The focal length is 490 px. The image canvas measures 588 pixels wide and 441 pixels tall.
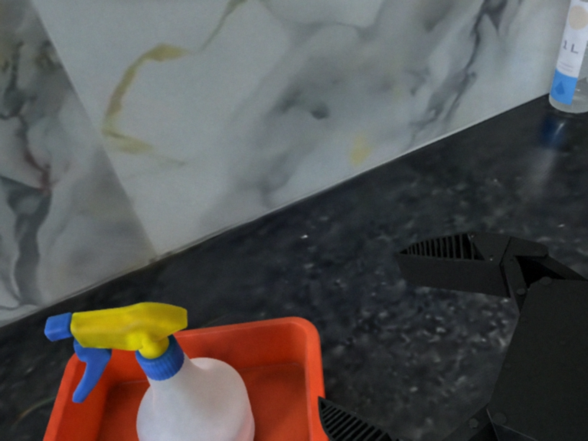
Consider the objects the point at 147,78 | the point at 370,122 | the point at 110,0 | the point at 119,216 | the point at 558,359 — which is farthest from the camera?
the point at 370,122

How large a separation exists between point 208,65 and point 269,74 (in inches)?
2.91

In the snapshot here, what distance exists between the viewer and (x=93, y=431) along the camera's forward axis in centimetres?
47.2

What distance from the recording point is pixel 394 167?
0.72 m

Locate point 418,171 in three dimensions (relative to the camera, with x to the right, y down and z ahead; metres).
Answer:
(0.178, -0.069, 0.705)

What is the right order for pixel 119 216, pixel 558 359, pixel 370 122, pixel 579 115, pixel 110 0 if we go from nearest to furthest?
1. pixel 558 359
2. pixel 110 0
3. pixel 119 216
4. pixel 370 122
5. pixel 579 115

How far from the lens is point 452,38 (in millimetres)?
648

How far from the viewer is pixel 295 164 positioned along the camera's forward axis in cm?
65.8

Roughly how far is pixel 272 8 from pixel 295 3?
26 millimetres

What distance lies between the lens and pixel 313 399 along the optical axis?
41.4 centimetres

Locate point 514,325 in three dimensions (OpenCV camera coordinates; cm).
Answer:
(22.7, 10.8, 50.8)

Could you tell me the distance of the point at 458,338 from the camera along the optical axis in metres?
0.51

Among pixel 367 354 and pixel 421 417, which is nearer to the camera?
pixel 421 417

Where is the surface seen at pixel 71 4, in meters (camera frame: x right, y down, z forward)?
(-0.197, -0.191, 0.437)

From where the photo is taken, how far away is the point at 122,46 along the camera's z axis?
47.6 centimetres

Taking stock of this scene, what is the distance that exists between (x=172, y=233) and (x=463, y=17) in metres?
0.47

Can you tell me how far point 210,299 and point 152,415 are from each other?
19.3cm

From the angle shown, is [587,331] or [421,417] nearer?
[587,331]

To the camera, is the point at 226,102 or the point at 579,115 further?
the point at 579,115

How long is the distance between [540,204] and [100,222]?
0.54m

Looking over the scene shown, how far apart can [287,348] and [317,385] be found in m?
0.08

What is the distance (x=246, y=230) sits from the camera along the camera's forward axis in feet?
2.18

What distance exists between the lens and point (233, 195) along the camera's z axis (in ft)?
2.11
